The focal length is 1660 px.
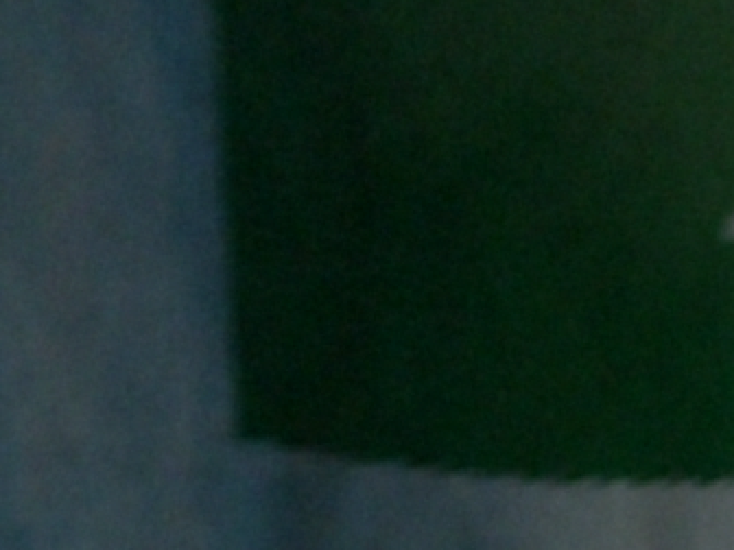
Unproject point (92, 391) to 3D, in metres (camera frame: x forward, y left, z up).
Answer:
(0.026, 0.004, -0.002)

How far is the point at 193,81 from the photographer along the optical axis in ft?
0.07

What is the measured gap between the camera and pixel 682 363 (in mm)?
29

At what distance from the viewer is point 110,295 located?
0.03 meters

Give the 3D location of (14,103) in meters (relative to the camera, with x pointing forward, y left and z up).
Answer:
(0.023, 0.005, 0.002)

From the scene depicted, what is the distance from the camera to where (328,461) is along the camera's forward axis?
27mm

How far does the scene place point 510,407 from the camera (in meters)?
0.03

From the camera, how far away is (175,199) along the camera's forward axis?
0.078 feet

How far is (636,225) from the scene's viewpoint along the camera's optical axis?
2.6cm

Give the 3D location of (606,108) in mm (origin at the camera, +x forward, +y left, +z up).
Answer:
(25, -3, 2)

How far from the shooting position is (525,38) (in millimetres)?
23

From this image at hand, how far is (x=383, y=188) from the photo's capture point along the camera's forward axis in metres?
0.02
